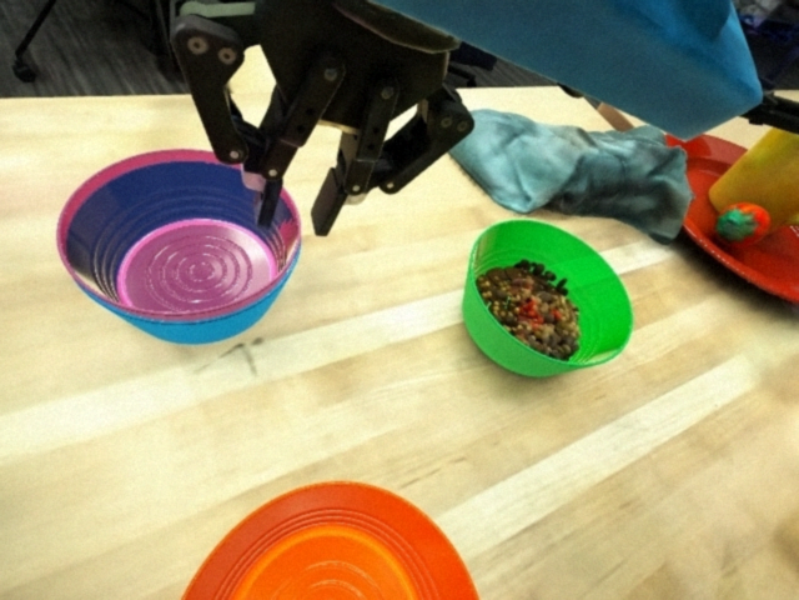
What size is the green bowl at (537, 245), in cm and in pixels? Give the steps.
True span ~ 12.0 cm
Opposite edges: (464, 287), (632, 315)
Span in pixels = sqrt((632 - 464)**2 + (315 - 287)**2) = 170 px
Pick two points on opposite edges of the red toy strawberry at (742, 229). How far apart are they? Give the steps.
True span ~ 4.3 cm
Opposite edges: (742, 204), (742, 247)
Span in pixels = 247 - 204 = 43 px
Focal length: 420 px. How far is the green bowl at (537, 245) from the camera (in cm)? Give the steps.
Distance from the camera = focal length * true span / span in pixels = 420 * 12.0 / 170 = 29.6 cm
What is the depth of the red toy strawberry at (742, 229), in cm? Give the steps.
Distance from the camera = focal length * true span / span in pixels = 420 * 4.3 / 43 = 42.0 cm
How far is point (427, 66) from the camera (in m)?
0.179
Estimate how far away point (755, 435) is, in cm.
31.8
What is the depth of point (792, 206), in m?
0.423
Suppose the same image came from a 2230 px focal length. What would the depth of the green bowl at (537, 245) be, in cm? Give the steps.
Distance from the camera = focal length * true span / span in pixels = 2230 * 12.0 / 170 = 157.4 cm
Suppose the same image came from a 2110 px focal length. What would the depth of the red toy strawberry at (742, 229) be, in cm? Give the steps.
Distance from the camera = focal length * true span / span in pixels = 2110 * 4.3 / 43 = 211.0 cm
